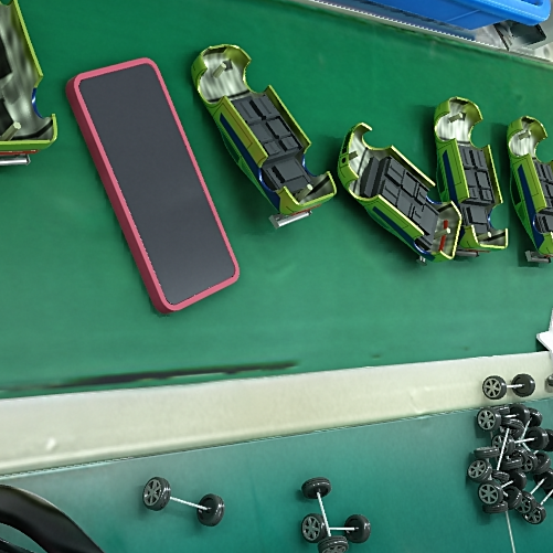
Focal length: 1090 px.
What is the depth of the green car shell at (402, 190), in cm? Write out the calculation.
Physical size ≈ 5.8 cm
Edge pixels: (374, 220), (421, 172)
Apparent size = √((421 − 374)² + (220 − 172)²) = 67 px
Depth = focal length × physical size / apparent size = 1090 × 5.8 / 67 = 94.4 cm
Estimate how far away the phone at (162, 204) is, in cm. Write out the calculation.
Physical size ≈ 16.8 cm
Edge pixels: (105, 66), (201, 298)
Apparent size = √((201 − 105)² + (298 − 66)²) = 251 px
Depth = focal length × physical size / apparent size = 1090 × 16.8 / 251 = 73.0 cm
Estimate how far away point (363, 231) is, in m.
0.89
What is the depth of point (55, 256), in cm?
68.4
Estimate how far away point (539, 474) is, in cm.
95.1
